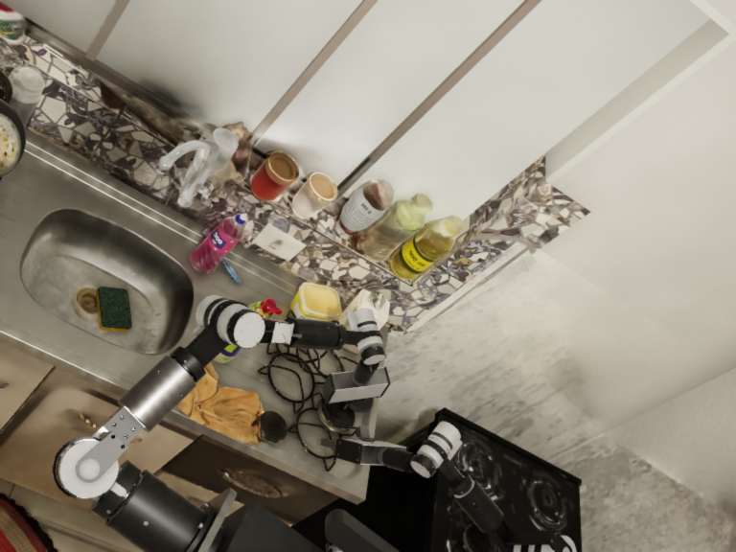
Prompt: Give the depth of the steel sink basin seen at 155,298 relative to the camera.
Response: 2.30 m

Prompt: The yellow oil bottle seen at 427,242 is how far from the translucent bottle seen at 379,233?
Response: 0.13 m

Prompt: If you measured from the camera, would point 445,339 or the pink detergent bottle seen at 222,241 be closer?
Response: The pink detergent bottle seen at 222,241

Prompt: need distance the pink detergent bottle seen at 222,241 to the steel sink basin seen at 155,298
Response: 0.26 m

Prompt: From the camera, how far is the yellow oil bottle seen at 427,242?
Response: 2.28 m

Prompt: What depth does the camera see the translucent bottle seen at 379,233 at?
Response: 2.32 m

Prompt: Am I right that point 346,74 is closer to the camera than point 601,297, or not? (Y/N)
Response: Y

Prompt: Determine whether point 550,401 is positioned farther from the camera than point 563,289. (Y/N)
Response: Y

